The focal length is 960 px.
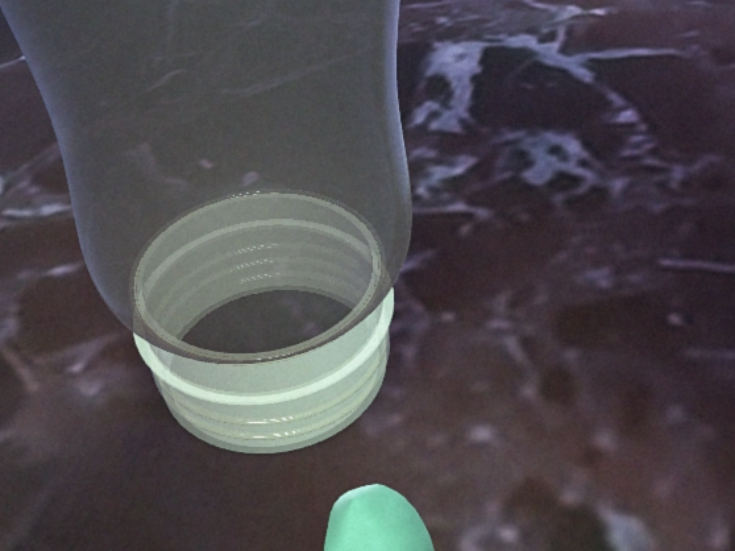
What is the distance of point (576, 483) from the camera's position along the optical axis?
7.05 inches

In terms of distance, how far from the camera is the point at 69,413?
198 millimetres

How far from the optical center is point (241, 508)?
0.179 m

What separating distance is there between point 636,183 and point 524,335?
63 millimetres

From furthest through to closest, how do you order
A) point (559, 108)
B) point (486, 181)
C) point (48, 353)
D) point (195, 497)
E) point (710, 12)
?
point (710, 12)
point (559, 108)
point (486, 181)
point (48, 353)
point (195, 497)

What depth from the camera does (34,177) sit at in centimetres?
26.1

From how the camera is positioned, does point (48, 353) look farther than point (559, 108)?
No

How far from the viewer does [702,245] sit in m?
0.226

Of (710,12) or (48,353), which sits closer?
(48,353)

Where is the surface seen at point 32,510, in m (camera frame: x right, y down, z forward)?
(-0.063, 0.045, 0.181)

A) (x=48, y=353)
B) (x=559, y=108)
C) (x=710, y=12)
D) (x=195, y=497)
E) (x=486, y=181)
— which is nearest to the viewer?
(x=195, y=497)

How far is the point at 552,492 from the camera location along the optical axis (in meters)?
0.178

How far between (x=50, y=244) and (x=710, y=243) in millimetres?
161

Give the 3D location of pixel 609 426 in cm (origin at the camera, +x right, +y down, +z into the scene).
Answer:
(4.8, 3.0, 18.8)

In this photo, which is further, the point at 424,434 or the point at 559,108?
the point at 559,108

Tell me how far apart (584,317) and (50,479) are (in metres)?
0.116

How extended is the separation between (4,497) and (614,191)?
0.521ft

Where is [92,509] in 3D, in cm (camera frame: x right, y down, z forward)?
(-5.2, 4.4, 18.0)

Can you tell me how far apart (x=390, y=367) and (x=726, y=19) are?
0.593ft

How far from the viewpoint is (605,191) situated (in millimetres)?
243

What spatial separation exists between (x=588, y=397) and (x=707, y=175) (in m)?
0.084

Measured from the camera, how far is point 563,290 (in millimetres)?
217

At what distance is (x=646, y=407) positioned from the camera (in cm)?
19.1
